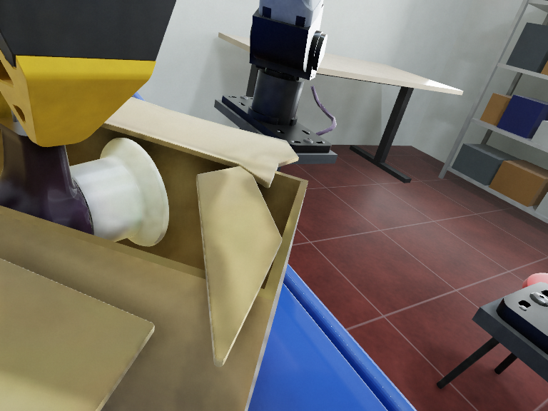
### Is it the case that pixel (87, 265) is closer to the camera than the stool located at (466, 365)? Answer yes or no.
Yes

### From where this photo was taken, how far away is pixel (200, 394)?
Approximately 4.3 inches

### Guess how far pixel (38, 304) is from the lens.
Approximately 3.0 inches

